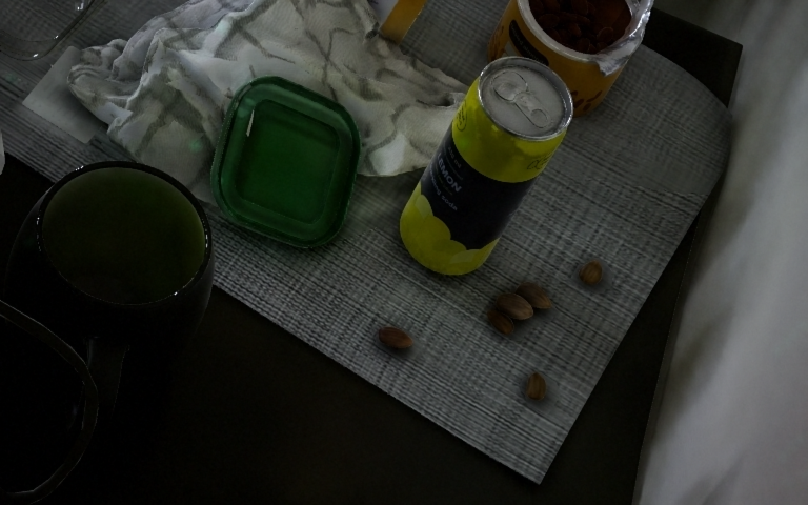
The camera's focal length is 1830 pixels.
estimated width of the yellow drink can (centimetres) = 5.6
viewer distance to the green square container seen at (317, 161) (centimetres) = 106.7
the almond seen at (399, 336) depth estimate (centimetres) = 104.0
